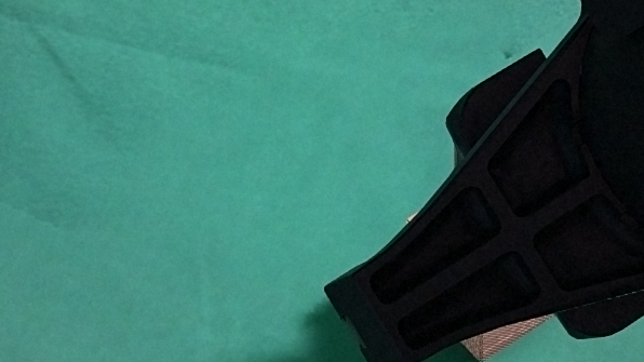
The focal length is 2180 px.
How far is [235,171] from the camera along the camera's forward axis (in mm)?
587

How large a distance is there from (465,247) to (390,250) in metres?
0.02

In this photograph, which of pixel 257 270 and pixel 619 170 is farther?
pixel 257 270

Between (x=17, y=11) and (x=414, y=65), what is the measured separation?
116 millimetres

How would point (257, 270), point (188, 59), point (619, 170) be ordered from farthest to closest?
1. point (188, 59)
2. point (257, 270)
3. point (619, 170)

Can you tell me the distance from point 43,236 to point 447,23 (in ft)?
0.43

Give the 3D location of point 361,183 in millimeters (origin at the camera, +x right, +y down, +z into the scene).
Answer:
(11, 1, 582)

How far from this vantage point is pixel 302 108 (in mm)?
599

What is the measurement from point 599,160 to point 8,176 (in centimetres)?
22.8

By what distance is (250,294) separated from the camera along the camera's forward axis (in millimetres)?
561

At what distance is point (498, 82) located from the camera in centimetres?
42.8

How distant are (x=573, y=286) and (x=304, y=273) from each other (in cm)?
16.6

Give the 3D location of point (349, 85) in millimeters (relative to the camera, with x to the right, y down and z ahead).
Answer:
(8, -26, 603)

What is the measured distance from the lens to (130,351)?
21.77 inches

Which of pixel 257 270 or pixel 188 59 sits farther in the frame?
pixel 188 59

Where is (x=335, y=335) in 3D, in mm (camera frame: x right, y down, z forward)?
(3, 39, 552)

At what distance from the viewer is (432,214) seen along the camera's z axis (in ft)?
1.30

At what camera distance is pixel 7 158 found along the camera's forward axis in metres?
0.59

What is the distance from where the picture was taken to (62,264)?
57.1cm

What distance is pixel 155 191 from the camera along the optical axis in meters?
0.58

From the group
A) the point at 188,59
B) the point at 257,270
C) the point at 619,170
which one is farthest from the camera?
the point at 188,59

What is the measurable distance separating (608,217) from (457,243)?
0.03 m
